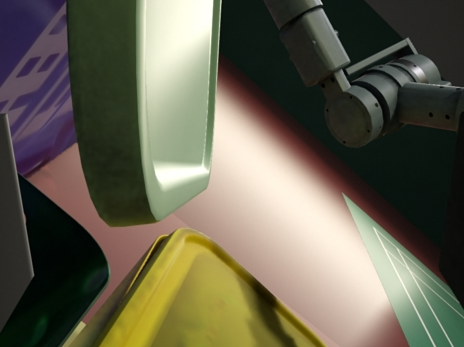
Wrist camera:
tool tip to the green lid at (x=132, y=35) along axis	2.4 centimeters.
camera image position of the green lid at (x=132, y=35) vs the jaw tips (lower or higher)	Higher.
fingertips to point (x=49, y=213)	39.5 centimeters.
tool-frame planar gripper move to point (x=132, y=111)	2.0 centimeters to the left and 0.7 centimeters up.
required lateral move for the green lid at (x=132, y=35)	Left.
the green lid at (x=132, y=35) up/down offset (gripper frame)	2.2 centimeters up.
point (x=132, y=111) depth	11.6 centimeters.
